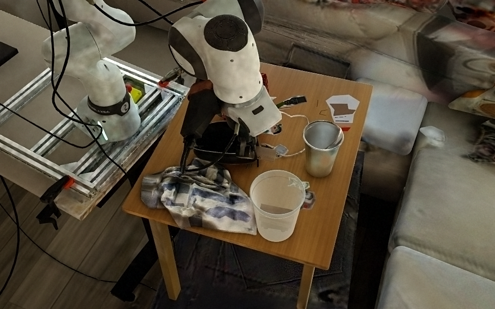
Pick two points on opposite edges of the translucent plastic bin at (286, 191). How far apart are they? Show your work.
Real span ~ 16.1 cm
Opposite edges: (262, 236), (285, 170)
Span in the image = sqrt((285 - 262)**2 + (236 - 170)**2) = 70 px
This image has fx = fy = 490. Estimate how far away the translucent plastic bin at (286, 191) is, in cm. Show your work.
Distance = focal length * real span / span in the image = 490 * 16.1 / 70 = 112.7 cm
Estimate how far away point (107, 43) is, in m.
1.286
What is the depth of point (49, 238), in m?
2.183
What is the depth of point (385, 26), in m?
2.082
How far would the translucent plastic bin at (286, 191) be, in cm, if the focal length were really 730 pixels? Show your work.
Distance = focal length * real span / span in the image = 730 * 16.1 / 70 = 167.9 cm
